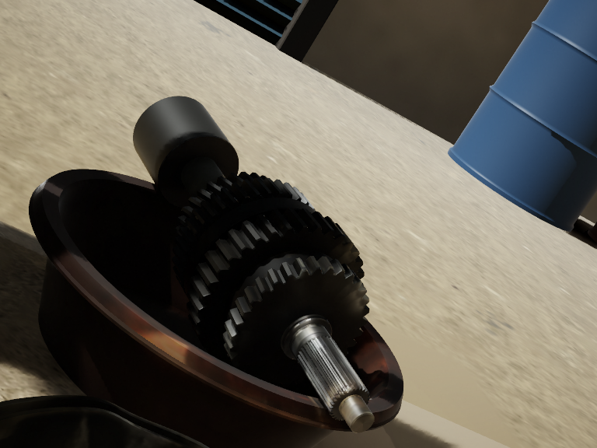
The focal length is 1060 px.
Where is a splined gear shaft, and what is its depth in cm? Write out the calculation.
Pixel: (294, 306)
Opposite edges: (197, 336), (312, 206)
Size in the image = √((312 - 197)² + (336 - 206)²) = 174 px
Actual size ≈ 17.0 cm
Depth = focal length × actual size / size in the image = 1060 × 17.0 / 174 = 103.6 cm
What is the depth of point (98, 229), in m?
1.176
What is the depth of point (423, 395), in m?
1.507
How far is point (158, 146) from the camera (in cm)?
119.3
